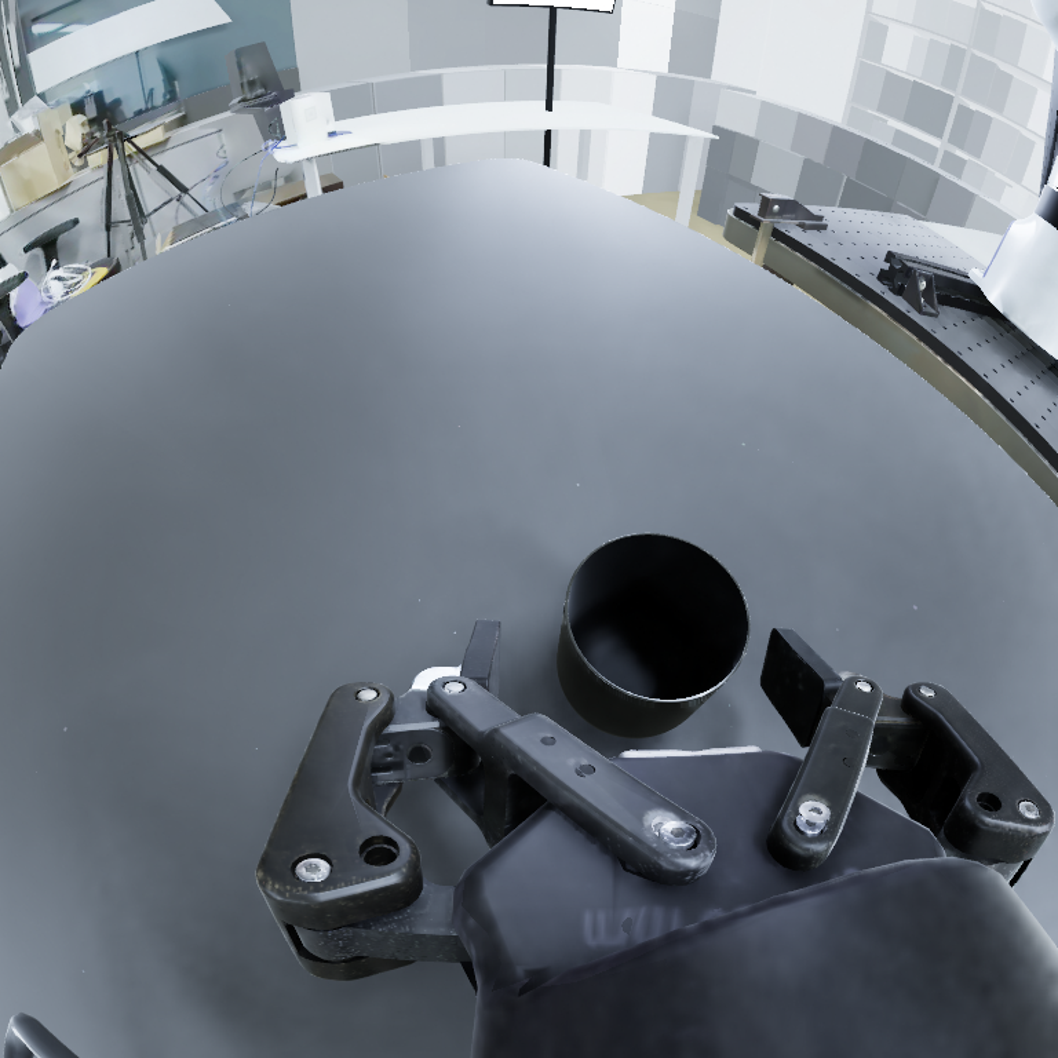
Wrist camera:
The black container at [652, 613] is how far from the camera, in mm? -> about 183 mm
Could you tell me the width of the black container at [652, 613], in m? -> about 0.061 m
